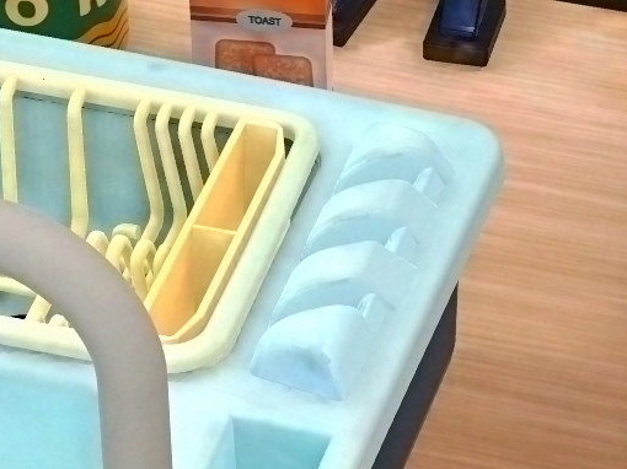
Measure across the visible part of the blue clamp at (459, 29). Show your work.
True span ≈ 2.5 cm
Edges: (429, 26), (497, 34)
Span in pixels = √((497 - 429)² + (34 - 26)²) = 68 px
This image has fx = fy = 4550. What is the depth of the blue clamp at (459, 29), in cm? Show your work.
Depth = focal length × true span / span in pixels = 4550 × 2.5 / 68 = 167.3 cm
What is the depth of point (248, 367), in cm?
141.3
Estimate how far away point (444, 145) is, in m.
1.485
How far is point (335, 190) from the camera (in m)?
1.461
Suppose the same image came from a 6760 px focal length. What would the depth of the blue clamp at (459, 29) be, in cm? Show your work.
Depth = focal length × true span / span in pixels = 6760 × 2.5 / 68 = 248.5 cm
